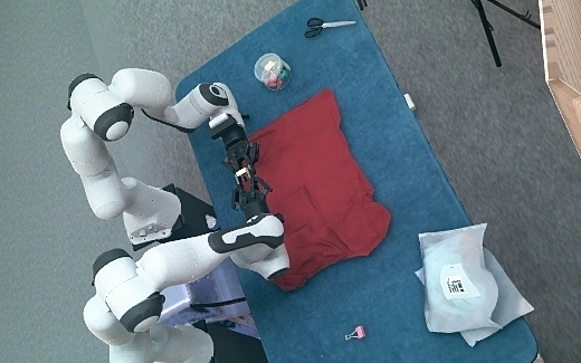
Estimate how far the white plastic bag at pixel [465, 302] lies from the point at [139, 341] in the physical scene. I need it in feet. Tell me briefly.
That's roughly 3 ft.
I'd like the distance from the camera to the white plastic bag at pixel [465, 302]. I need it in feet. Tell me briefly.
Around 7 ft.
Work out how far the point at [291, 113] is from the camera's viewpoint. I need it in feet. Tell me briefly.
Around 9 ft.
